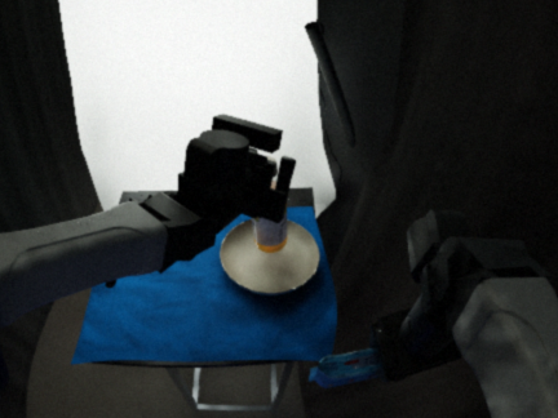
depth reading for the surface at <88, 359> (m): 0.489
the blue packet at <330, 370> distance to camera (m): 0.388
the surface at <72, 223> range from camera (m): 0.257
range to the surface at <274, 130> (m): 0.413
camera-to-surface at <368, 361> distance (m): 0.396
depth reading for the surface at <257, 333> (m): 0.571
